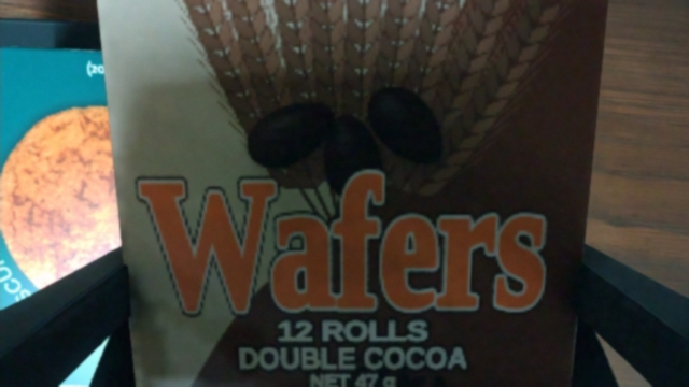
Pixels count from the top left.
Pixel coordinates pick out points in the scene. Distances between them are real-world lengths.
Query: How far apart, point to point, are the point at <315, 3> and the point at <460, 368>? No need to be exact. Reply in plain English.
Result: That's roughly 6 centimeters.
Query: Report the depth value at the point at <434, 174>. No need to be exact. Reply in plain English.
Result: Looks like 7 centimeters.
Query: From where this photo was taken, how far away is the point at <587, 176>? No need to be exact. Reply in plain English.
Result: The camera is 7 centimeters from the point at <587, 176>.
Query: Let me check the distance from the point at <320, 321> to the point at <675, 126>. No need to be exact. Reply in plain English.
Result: 24 centimeters
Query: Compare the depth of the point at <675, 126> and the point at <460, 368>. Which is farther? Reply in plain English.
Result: The point at <675, 126>.
